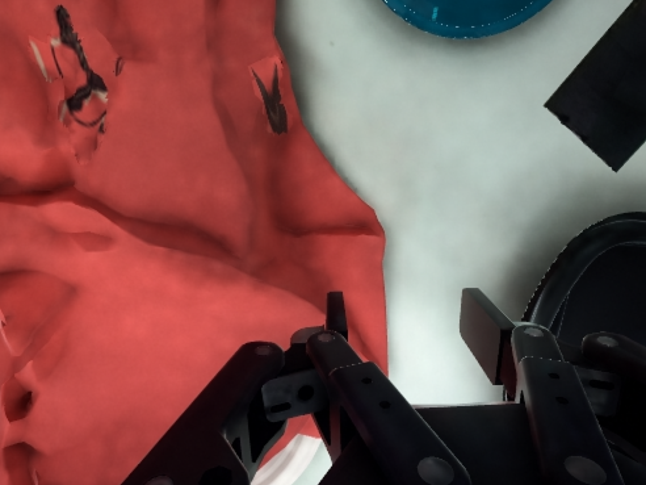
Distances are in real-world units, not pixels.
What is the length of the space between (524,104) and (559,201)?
0.167 ft

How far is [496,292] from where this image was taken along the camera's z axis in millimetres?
206

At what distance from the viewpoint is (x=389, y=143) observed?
0.19 m

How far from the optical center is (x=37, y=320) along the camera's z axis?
159 mm

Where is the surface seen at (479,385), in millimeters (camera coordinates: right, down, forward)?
(88, 80, 222)

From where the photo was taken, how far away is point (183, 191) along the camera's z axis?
0.14 metres

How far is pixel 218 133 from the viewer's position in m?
0.14

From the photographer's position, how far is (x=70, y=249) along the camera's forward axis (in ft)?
0.49

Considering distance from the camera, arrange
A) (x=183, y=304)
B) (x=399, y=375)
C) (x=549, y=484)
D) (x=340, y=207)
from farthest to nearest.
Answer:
(x=399, y=375) > (x=340, y=207) > (x=183, y=304) > (x=549, y=484)

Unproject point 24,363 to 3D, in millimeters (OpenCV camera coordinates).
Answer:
(-117, 47, 158)

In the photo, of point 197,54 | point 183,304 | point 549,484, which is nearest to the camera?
point 549,484

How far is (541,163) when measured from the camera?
0.19m

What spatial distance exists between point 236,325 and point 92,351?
2.35 inches

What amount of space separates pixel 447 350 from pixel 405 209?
0.08 metres

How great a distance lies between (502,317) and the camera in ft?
0.44

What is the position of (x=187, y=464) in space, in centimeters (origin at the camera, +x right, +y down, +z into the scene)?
(-2.6, 4.2, 7.6)

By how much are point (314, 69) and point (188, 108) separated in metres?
0.07

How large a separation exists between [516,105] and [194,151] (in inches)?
5.66

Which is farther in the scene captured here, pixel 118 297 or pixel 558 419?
pixel 118 297

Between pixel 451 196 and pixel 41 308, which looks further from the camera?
pixel 451 196

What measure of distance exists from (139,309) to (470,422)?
0.435ft

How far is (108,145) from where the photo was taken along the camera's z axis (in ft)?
0.47

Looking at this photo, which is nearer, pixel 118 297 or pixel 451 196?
pixel 118 297
